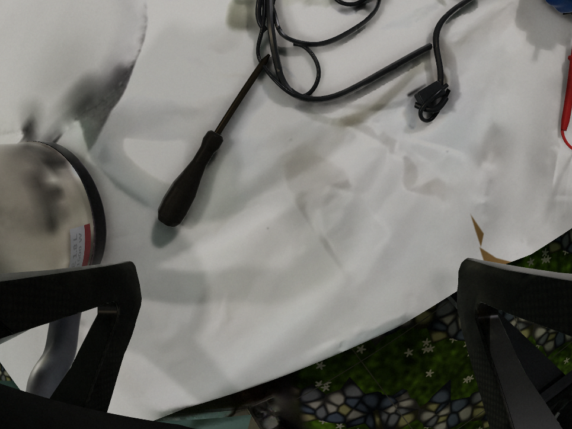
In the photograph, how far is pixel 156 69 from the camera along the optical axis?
0.295 metres

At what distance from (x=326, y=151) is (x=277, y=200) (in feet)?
0.188

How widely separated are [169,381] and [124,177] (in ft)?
0.690

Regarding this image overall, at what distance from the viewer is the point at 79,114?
0.307 metres

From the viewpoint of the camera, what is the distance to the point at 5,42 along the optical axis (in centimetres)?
30.3

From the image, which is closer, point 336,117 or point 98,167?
point 336,117

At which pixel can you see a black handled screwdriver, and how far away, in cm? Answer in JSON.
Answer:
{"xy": [170, 213], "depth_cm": 28.8}

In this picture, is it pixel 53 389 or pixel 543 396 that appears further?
pixel 543 396

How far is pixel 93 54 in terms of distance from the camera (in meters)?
0.297

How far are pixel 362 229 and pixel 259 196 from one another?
0.294ft

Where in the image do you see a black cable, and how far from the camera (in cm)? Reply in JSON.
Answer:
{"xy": [437, 92], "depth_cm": 26.2}

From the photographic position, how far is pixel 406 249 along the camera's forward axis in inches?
11.78

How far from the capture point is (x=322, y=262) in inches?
12.11

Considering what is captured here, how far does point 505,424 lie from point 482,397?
0.012 meters

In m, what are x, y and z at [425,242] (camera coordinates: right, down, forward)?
(0.119, 0.023, 0.297)

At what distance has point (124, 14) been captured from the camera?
0.289 metres

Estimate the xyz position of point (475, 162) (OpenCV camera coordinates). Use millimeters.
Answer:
(162, -45, 282)

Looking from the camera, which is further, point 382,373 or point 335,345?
point 382,373

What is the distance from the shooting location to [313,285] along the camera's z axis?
0.311 meters
